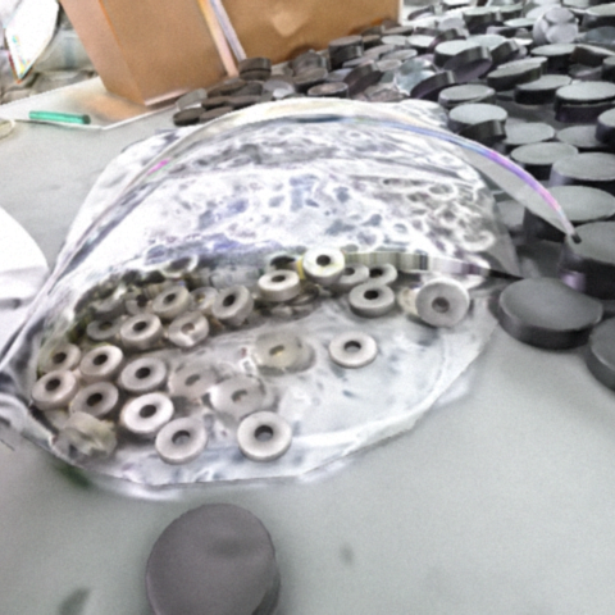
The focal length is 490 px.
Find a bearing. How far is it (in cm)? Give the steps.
Position in the image: (164, 304)
Endpoints: (155, 313), (189, 293)
Size in the image = sqrt((189 - 155)^2 + (313 - 293)^2) = 39 px
True size: about 1.8 cm
Depth = focal length * true size / size in the image = 490 * 1.8 / 39 = 22.6 cm
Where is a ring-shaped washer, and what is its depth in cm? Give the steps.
Position in the image: (159, 402)
Endpoints: (129, 433), (166, 396)
Size in the image = sqrt((166 - 129)^2 + (433 - 396)^2) = 52 px
True size: about 1.9 cm
Depth = focal length * true size / size in the image = 490 * 1.9 / 52 = 17.9 cm
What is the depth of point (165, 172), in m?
0.292
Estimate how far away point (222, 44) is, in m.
0.526
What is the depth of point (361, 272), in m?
0.226
